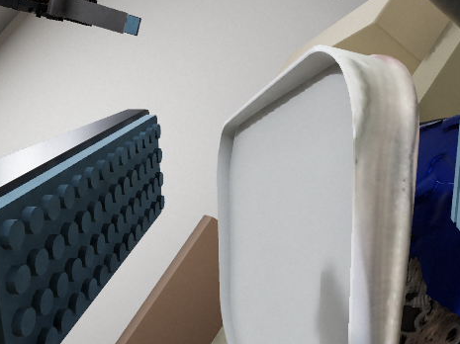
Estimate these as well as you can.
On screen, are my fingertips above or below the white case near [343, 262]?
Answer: above
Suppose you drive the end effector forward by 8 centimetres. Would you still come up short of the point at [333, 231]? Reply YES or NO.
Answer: NO
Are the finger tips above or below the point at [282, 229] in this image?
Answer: above
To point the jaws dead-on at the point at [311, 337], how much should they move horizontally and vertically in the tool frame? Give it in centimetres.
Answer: 0.2 right and 8.1 down
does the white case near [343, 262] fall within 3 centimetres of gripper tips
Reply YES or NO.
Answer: NO
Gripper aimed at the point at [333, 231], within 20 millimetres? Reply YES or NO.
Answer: NO
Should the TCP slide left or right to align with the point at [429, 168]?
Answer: right
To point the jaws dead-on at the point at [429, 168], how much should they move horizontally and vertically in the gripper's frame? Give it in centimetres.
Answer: 7.2 right and 5.2 down
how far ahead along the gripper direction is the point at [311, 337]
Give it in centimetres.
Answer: 5.3
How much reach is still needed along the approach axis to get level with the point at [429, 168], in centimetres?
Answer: 17.9
